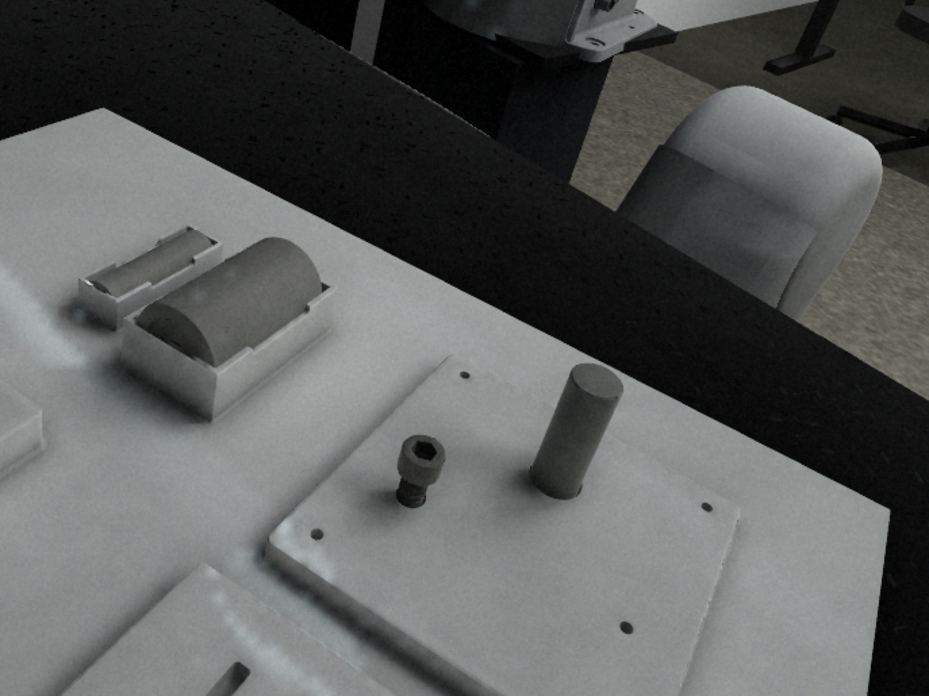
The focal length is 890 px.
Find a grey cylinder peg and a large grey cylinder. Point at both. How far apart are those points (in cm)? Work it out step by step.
Grey cylinder peg: at (563, 448), depth ≈ 26.5 cm
Large grey cylinder: at (273, 279), depth ≈ 29.7 cm
Offset in the image plane ≈ 10.5 cm
Depth offset = 29.7 − 26.5 = 3.2 cm
Total distance = √(offset in the image plane² + depth offset²) = √(10.5² + 3.2²) = 11.0 cm
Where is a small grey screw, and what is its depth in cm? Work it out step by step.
Pixel: (425, 470)
Edges: (405, 506), (428, 436)
Size in pixels = √((428 − 405)² + (506 − 436)²) = 74 px
Real size ≈ 2.2 cm
Distance from the camera = focal length × real size ÷ size in pixels = 890 × 2.2 ÷ 74 = 26.5 cm
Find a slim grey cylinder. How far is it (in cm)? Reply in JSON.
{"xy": [158, 260], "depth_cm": 31.9}
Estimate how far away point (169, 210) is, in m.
0.374
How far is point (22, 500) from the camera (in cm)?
24.1
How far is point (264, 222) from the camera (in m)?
0.382
